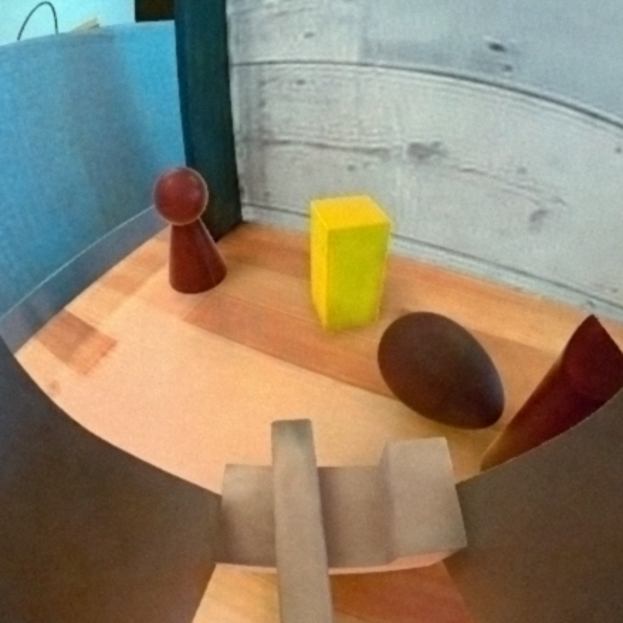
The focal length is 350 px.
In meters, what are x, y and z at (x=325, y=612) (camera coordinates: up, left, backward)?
(-0.060, -0.003, -0.052)

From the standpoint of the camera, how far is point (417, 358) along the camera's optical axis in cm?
12.1

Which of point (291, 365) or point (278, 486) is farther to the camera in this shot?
point (291, 365)

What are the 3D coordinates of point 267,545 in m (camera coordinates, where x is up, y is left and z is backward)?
(-0.057, 0.011, -0.072)

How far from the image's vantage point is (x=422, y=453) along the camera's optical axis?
7.5 centimetres

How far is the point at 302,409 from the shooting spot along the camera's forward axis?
0.15 m

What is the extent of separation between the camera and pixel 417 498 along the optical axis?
67 mm

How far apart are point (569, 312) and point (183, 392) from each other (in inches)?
9.08

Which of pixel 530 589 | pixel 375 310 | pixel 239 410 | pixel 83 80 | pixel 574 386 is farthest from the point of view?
pixel 83 80

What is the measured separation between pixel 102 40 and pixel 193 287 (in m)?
0.25

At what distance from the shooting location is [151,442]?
132 mm

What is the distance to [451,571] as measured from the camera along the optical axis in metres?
0.06

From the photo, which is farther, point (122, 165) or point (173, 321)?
point (122, 165)

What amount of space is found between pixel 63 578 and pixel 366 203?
16.1cm

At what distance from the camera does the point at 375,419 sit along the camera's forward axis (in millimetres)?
142

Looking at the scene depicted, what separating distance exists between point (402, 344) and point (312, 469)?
0.07 meters

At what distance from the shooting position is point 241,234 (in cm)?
25.1

